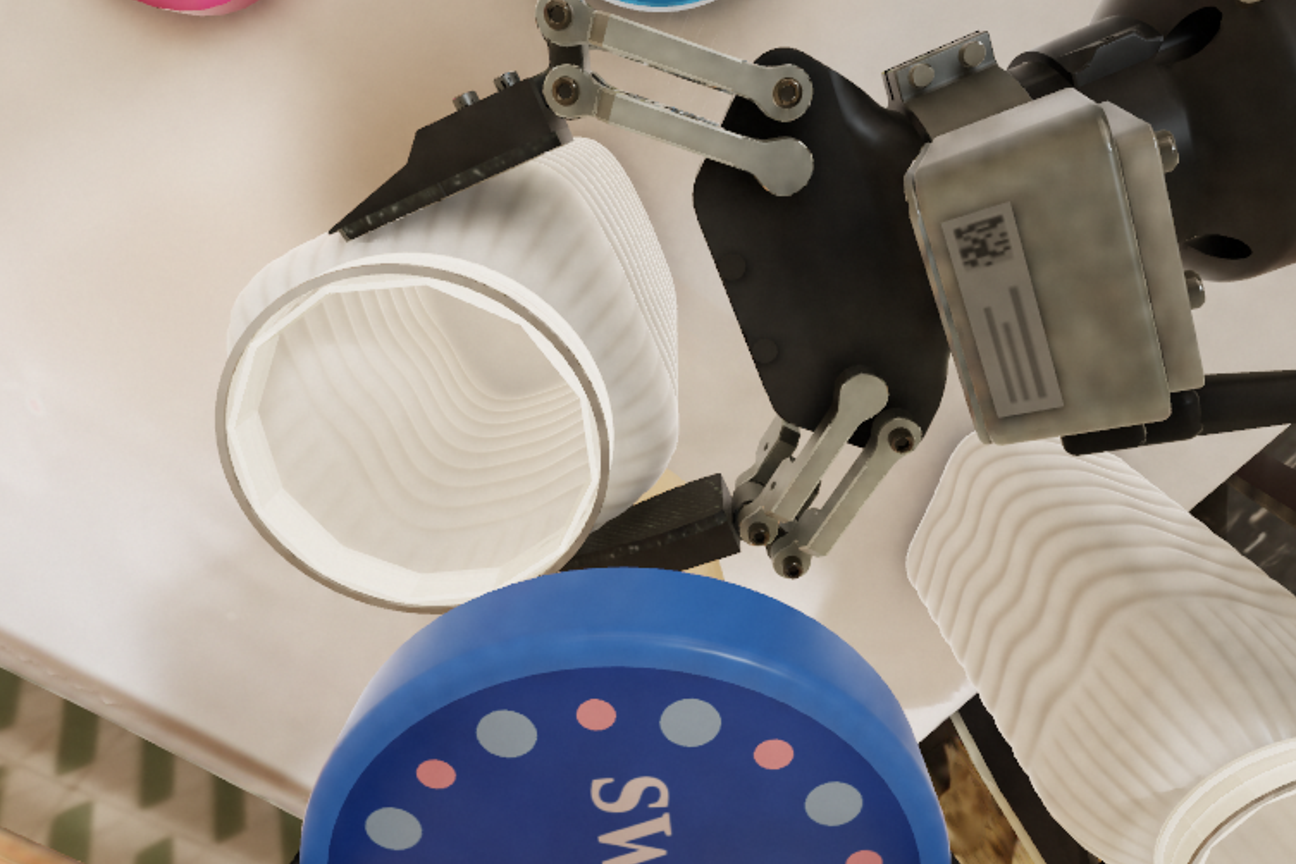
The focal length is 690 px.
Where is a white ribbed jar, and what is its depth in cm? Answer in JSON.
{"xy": [1200, 754], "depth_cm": 21.4}
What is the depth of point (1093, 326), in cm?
8.5
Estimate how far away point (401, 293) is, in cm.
30.3
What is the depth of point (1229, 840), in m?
0.276
